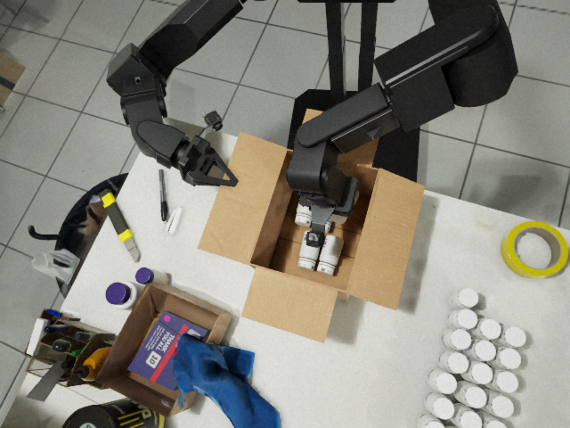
Prompt: Can you tell how far the blue cloth at (242, 409) is from the camera?
Response: Approx. 0.774 m.

Prompt: Compute the depth of the white jar at (495, 400) in camera coordinates.
Response: Approx. 0.674 m.

Prompt: i need the depth for pixel (415, 202)
Response: Approx. 0.754 m.

Prompt: Camera-wise, the yellow tape roll at (541, 229) or pixel (191, 217), which is closer?
Response: The yellow tape roll at (541, 229).

